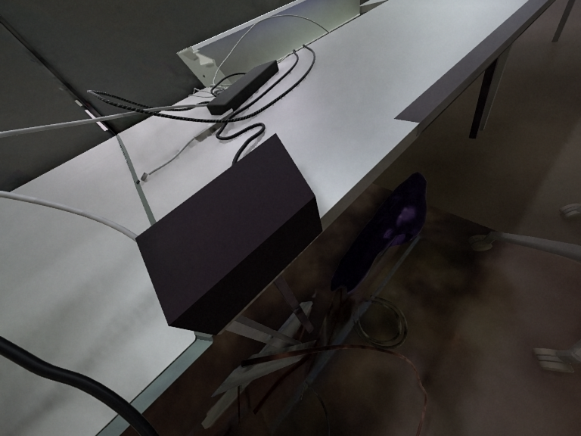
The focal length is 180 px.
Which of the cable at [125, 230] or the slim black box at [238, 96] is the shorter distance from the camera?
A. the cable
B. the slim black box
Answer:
A. the cable
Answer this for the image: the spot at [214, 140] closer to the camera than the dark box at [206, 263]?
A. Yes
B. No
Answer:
B. No
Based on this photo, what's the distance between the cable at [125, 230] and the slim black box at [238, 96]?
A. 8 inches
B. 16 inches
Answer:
B. 16 inches
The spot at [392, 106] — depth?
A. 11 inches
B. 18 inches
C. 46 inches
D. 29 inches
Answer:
A. 11 inches
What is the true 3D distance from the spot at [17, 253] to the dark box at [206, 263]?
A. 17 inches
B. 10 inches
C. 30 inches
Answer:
A. 17 inches
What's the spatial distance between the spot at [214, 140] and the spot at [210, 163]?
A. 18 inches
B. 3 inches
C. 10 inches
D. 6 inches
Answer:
B. 3 inches
